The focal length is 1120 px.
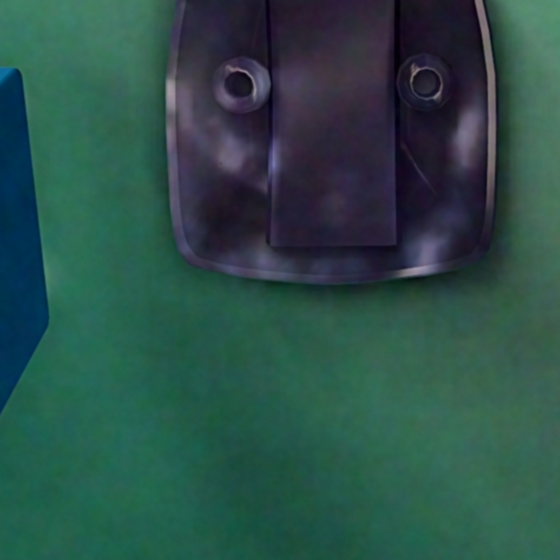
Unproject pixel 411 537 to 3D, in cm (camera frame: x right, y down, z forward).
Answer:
(1.7, 3.2, 14.0)

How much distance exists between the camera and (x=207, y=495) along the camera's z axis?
0.141m

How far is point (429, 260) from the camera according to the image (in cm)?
11.8

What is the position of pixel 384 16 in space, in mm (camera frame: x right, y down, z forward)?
(11, -28, 120)

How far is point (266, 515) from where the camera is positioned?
5.54 inches

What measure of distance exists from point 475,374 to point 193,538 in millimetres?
41

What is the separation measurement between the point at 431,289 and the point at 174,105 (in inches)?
1.52

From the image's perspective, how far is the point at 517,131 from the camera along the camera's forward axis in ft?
0.422

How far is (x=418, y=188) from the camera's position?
12.6 cm

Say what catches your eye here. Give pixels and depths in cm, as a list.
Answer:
- dark plastic shell (360,111): 12.3 cm

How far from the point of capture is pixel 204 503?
0.141 metres

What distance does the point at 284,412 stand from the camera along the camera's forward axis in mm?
138

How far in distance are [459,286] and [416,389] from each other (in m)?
0.014

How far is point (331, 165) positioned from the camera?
0.401ft
